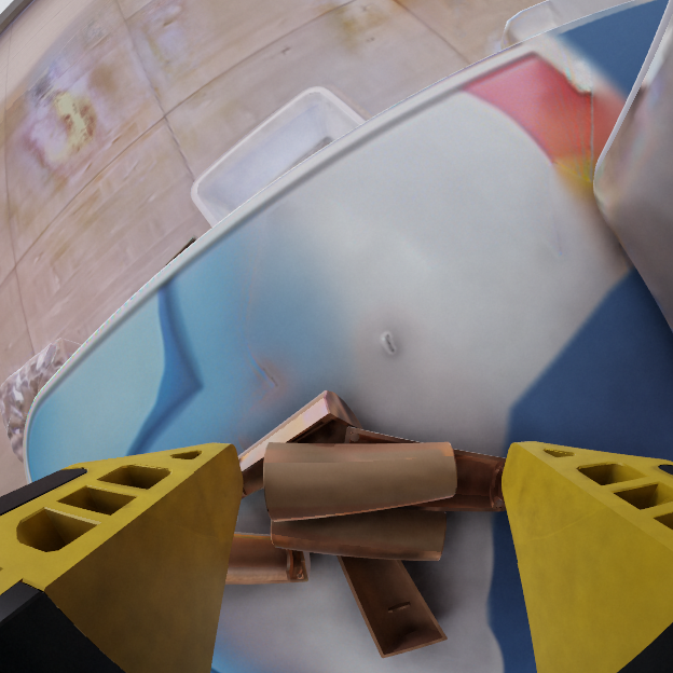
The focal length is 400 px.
Question: Distance of the point at 347,578 from camera < 0.04 metres? (yes/no)
Answer: no

Question: How far from the camera would you say the casing @ 396,627 is?
Answer: 0.105 metres

Question: how far apart the casing @ 396,627 and the point at 347,578
Answer: 0.028 metres

Question: Would you say the point at 56,77 is behind the point at 591,178, depth-wise, from the camera's view? (yes/no)
Answer: yes

Question: Give an estimate of the distance between the point at 365,262 and the point at 591,178.
Answer: 0.083 metres

Question: Camera distance of the cover @ 338,478?
Answer: 0.091 metres

Question: What's the camera depth reading for the point at 365,262?
Answer: 0.119 metres

Question: Of the point at 505,10 and the point at 378,480, which one is farther from the camera?
Answer: the point at 505,10

